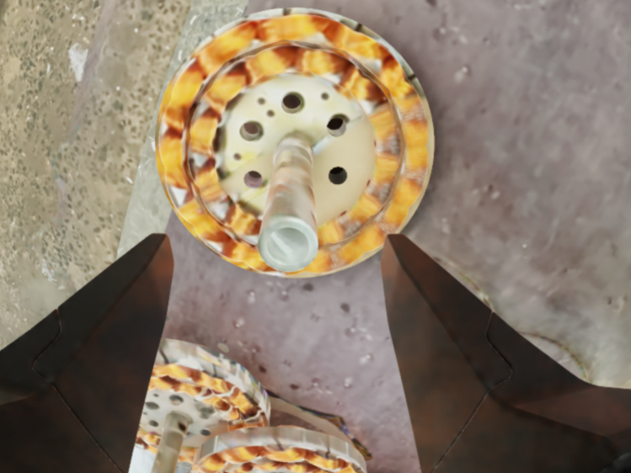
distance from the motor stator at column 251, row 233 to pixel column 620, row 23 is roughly 21.1 cm
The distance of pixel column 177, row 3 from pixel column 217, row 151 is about 120.4 cm.
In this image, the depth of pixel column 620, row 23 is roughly 14.7 cm.
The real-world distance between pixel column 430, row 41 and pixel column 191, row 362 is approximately 21.4 cm.
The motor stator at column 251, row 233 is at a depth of 18.7 cm.
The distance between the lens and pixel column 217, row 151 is 17.4 cm.
